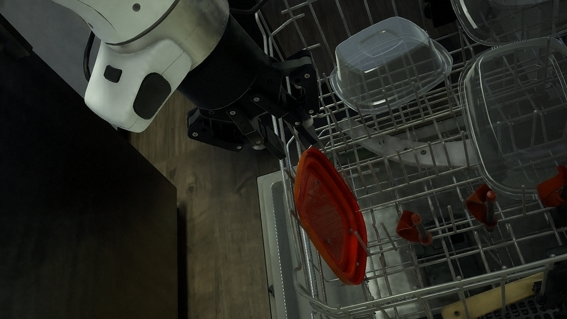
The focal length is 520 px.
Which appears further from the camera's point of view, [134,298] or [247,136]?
[134,298]

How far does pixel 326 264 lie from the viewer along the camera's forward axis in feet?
3.642

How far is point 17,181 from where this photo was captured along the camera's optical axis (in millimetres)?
884

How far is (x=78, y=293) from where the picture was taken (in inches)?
37.36

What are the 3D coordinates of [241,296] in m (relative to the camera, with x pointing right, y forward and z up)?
(-0.108, 1.333, -0.350)

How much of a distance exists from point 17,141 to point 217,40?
686 mm

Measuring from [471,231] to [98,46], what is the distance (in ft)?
4.178

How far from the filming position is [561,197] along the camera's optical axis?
616 mm

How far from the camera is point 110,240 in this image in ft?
3.592

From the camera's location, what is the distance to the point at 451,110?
2.457ft

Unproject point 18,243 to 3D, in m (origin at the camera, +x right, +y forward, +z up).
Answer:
(-0.429, 0.846, -0.135)

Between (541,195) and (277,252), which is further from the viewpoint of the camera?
(277,252)

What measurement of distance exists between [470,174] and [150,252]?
752 mm

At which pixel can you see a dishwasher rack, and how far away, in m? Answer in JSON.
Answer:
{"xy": [427, 155], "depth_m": 0.786}

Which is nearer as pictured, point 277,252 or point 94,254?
point 94,254

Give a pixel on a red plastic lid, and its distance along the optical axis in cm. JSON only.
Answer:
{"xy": [332, 217], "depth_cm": 69.4}

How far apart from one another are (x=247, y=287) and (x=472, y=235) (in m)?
0.584

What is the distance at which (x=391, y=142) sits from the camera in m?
0.820

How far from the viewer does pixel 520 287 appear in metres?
0.612
